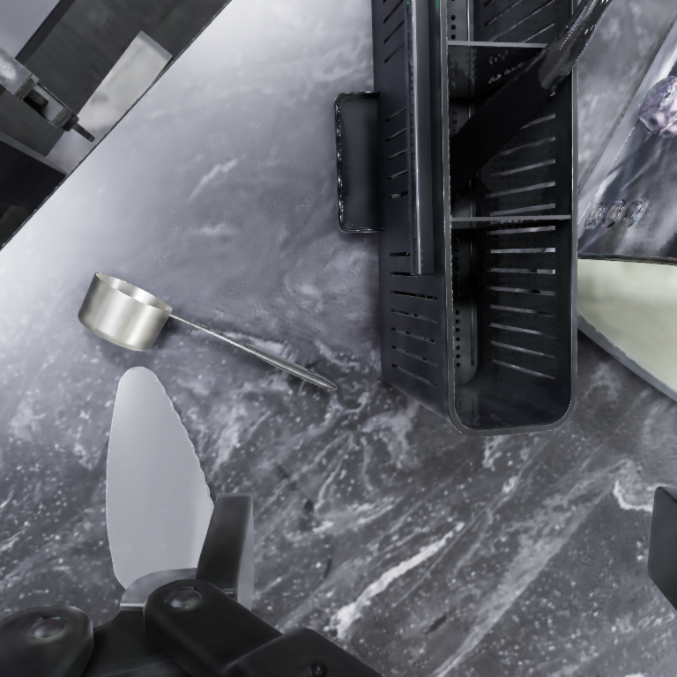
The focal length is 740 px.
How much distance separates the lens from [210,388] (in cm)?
41.1

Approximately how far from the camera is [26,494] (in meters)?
0.399

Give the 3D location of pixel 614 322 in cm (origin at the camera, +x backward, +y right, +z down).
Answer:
(-38.7, 14.5, -0.9)

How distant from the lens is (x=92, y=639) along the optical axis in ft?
0.344

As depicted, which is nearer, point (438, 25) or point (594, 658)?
point (438, 25)

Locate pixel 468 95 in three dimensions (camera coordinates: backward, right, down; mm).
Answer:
(-404, 71, -133)

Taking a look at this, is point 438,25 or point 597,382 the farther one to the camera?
point 597,382

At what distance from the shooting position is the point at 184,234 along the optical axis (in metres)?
0.399

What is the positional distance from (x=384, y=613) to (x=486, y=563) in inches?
2.73

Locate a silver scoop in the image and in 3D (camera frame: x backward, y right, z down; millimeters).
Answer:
[109, 312], at (-357, -111, -13)

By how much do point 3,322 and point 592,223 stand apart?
315mm

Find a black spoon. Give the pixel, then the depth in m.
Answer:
(498, 122), 0.341 m

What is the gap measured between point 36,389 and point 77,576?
0.352 ft

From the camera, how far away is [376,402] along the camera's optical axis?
43.0cm

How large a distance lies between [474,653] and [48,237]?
1.152 feet

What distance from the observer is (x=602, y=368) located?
0.454 m

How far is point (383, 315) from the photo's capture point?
16.30 inches

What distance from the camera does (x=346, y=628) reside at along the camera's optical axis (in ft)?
1.448
